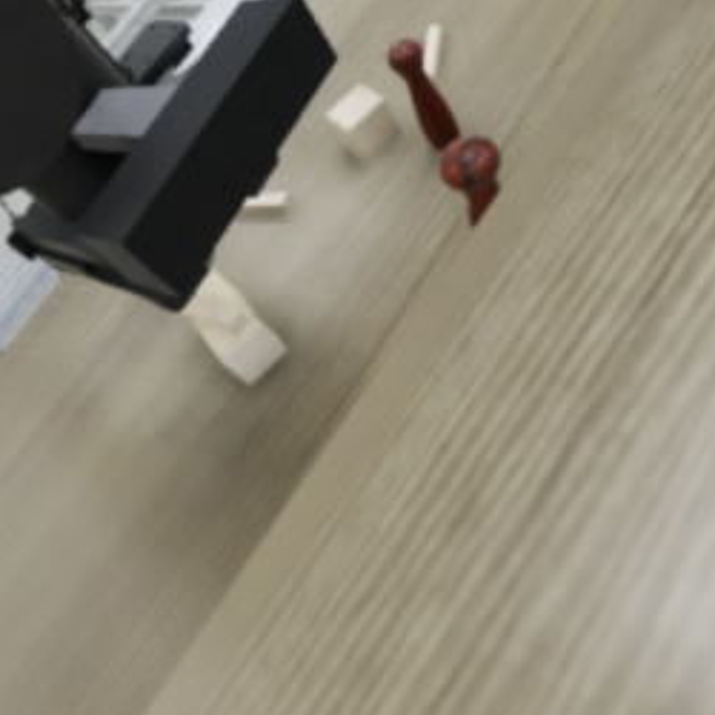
Operator: Depth of the light wooden block located at x=255, y=347 from the viewer? Measure in centimeters. Leave out the unit.
Robot: 35.0
Operator: Depth of the light wooden cube located at x=361, y=107 from the viewer? Measure in centimeters. Leave out the unit.
Robot: 38.9
Operator: Depth of the spot at x=215, y=115 from the viewer? Measure in centimeters. Leave out the unit.
Robot: 16.9
Operator: Depth of the spot at x=624, y=590 from the viewer? Measure in centimeters. Leave out the unit.
Robot: 13.0
